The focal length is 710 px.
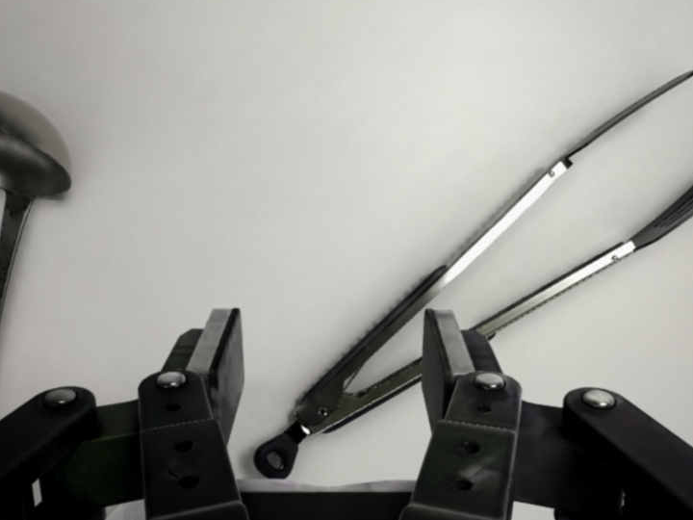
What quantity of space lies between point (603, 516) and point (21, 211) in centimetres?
39.7

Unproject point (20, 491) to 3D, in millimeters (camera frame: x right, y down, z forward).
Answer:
(-50, 35, 108)

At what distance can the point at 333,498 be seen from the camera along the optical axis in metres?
0.102

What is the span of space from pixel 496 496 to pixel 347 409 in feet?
1.119

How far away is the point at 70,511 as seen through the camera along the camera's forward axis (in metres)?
0.126

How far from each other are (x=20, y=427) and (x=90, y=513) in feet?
0.075

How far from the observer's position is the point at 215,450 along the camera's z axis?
0.101m

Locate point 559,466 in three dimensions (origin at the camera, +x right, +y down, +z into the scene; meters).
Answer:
(0.037, 0.036, 0.125)

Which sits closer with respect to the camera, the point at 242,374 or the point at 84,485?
the point at 84,485

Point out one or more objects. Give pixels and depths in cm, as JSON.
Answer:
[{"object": "silver metal ladle", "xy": [18, 152], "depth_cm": 43.1}]

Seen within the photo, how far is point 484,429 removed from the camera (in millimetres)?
107

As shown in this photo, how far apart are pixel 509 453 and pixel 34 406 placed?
0.080m

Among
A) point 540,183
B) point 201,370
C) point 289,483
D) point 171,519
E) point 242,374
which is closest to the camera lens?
point 171,519

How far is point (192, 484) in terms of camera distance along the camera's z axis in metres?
0.096

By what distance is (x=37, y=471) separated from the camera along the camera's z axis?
0.366ft

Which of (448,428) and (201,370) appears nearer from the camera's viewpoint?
(448,428)

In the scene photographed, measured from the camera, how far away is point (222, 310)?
0.560ft

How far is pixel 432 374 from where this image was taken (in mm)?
157
